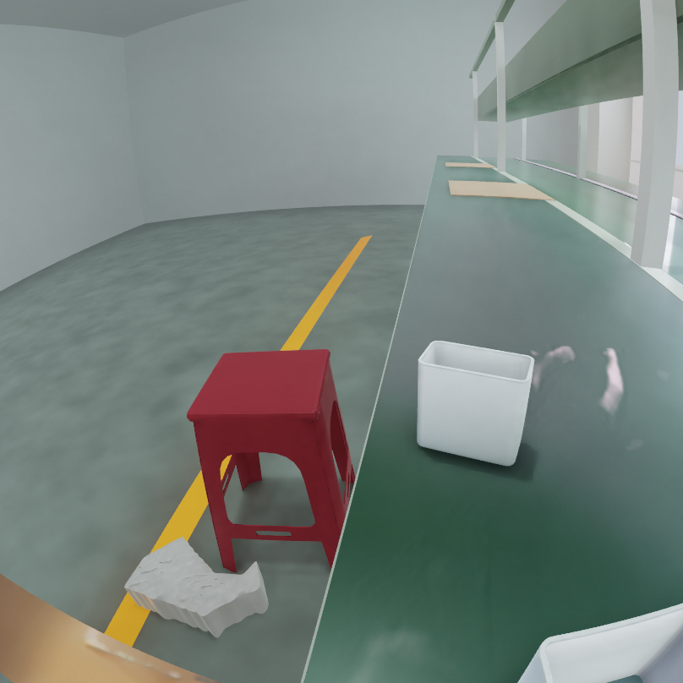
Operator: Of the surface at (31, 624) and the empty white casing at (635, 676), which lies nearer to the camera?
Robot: the empty white casing at (635, 676)
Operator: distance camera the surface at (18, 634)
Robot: 44.8 centimeters
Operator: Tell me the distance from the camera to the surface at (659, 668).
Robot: 9.6 centimeters
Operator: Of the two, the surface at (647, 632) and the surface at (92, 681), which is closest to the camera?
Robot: the surface at (647, 632)
